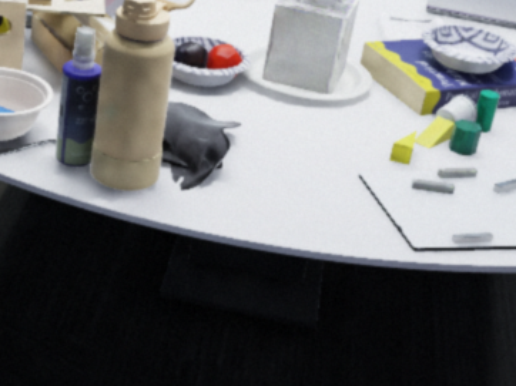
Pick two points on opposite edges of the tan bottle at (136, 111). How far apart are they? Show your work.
Actual size ≈ 9.0 cm
Opposite edges: (97, 107), (166, 114)
Size in pixels = √((166 − 97)² + (114 − 107)²) = 69 px
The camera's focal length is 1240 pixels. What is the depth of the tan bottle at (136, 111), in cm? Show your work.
Distance from the camera = focal length × actual size ÷ size in pixels = 1240 × 9.0 ÷ 69 = 161.7 cm
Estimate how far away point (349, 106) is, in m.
1.928
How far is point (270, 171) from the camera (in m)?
1.714
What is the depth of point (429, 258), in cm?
155.0
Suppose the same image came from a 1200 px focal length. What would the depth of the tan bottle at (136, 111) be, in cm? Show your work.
Distance from the camera = focal length × actual size ÷ size in pixels = 1200 × 9.0 ÷ 69 = 156.5 cm
